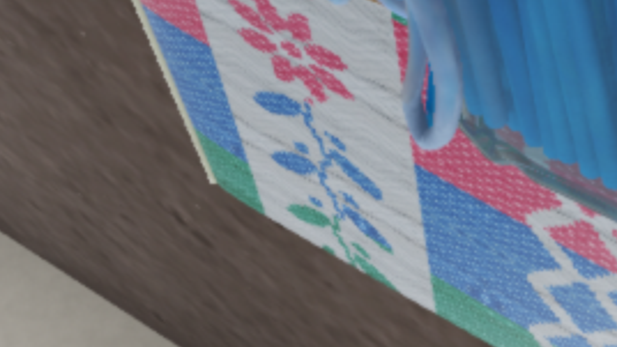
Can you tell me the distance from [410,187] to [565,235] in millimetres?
150

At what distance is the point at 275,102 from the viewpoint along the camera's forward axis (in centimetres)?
116.8

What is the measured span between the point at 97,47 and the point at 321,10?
3.588 ft

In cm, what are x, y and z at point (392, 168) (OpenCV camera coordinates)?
(6.5, -0.4, 111.9)

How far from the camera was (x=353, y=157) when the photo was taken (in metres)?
1.150

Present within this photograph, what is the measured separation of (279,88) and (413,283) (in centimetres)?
24.1

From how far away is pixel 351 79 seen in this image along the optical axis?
1047 mm

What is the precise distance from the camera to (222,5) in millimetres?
1094

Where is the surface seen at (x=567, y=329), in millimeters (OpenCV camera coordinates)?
(205, 124, 1140)

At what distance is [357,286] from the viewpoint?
2.103 metres

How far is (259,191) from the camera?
4.435 feet

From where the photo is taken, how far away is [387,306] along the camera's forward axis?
6.849 feet

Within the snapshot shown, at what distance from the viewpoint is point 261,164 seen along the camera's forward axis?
1293 mm

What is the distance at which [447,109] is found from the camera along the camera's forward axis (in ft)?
1.097

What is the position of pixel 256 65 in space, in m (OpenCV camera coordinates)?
(-0.040, -0.084, 1.136)
